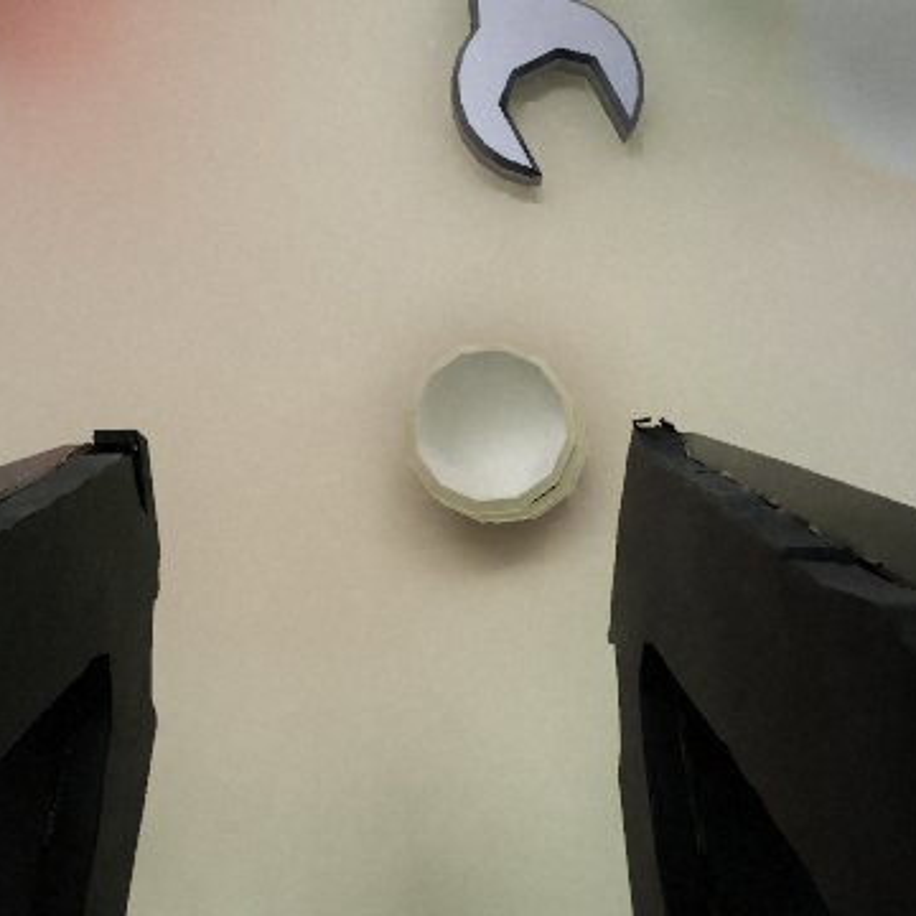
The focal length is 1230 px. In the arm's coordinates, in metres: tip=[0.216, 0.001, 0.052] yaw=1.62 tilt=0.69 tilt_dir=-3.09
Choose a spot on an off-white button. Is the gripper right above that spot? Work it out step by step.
Off-white button: pixel (479, 400)
Going straight down, the gripper lands at: (401, 565)
Error right in the picture ≈ 0.008 m
Error up in the picture ≈ 0.015 m
Picture right, in the arm's axes = (cos(yaw), sin(yaw)) = (cos(1.62), sin(1.62)) = (-0.049, 0.999)
Picture up, in the arm's axes = (-sin(yaw), cos(yaw)) = (-0.999, -0.049)
Move = error right · picture right + error up · picture up = 0.008 · (-0.049, 0.999) + 0.015 · (-0.999, -0.049) = (-0.015, 0.007) m
Target = tip + move = (0.216, 0.001) + (-0.015, 0.007) = (0.201, 0.008) m
Length of the move = √((-0.015)² + 0.007²) = 0.017 m
Lined up (within 0.02 m)? 0.017 < 0.02, so yes
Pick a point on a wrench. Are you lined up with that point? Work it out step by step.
Wrench: pixel (535, 47)
Going straight down, the gripper lands at: (401, 565)
Error right in the picture ≈ 0.015 m
Error up in the picture ≈ 0.053 m
Picture right, in the arm's axes = (cos(yaw), sin(yaw)) = (cos(1.62), sin(1.62)) = (-0.049, 0.999)
Picture up, in the arm's axes = (-sin(yaw), cos(yaw)) = (-0.999, -0.049)
Move = error right · picture right + error up · picture up = 0.015 · (-0.049, 0.999) + 0.053 · (-0.999, -0.049) = (-0.054, 0.012) m
Target = tip + move = (0.216, 0.001) + (-0.054, 0.012) = (0.162, 0.013) m
Length of the move = √((-0.054)² + 0.012²) = 0.055 m
Lined up (within 0.02 m)? 0.055 ≥ 0.02, so no
